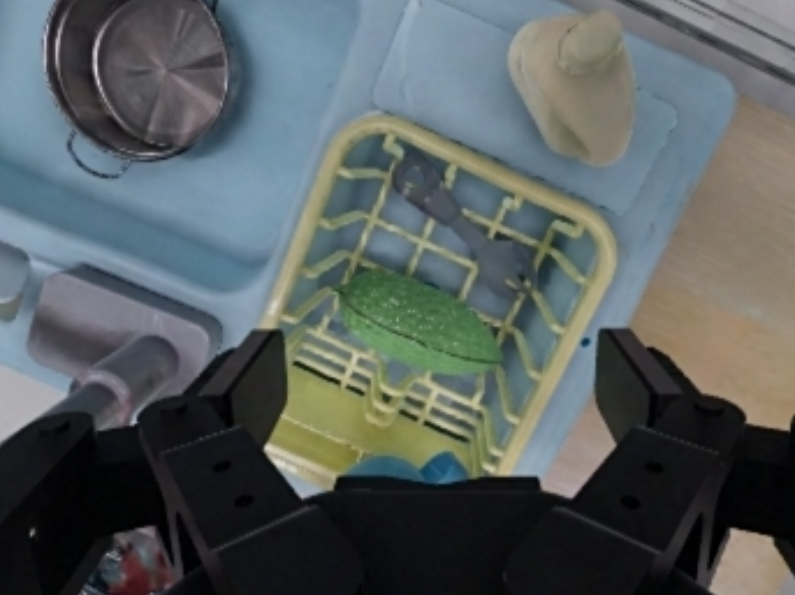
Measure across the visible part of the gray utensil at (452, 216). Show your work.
True span ≈ 10.2 cm
Edges: (398, 162), (528, 291)
Apparent span = √((528 − 398)² + (291 − 162)²) = 183 px
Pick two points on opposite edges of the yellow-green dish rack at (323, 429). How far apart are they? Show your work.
True span ≈ 14.0 cm
Edges: (282, 265), (553, 393)
Apparent span = √((553 − 282)² + (393 − 265)²) = 300 px
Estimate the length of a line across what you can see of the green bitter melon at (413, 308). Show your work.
True span ≈ 8.6 cm
Edges: (350, 281), (497, 345)
Apparent span = √((497 − 350)² + (345 − 281)²) = 160 px
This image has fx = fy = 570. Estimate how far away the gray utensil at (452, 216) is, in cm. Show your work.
Distance = focal length × true span / apparent span = 570 × 10.2 / 183 = 31.8 cm
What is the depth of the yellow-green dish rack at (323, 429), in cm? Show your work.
Distance = focal length × true span / apparent span = 570 × 14.0 / 300 = 26.6 cm
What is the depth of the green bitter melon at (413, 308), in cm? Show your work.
Distance = focal length × true span / apparent span = 570 × 8.6 / 160 = 30.6 cm
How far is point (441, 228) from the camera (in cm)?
32.8
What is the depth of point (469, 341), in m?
0.299
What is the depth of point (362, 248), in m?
0.326
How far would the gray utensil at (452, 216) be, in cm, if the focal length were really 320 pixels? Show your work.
Distance = focal length × true span / apparent span = 320 × 10.2 / 183 = 17.8 cm
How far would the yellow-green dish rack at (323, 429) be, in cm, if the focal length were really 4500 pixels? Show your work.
Distance = focal length × true span / apparent span = 4500 × 14.0 / 300 = 210.0 cm
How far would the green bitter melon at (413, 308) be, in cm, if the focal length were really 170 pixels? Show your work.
Distance = focal length × true span / apparent span = 170 × 8.6 / 160 = 9.1 cm
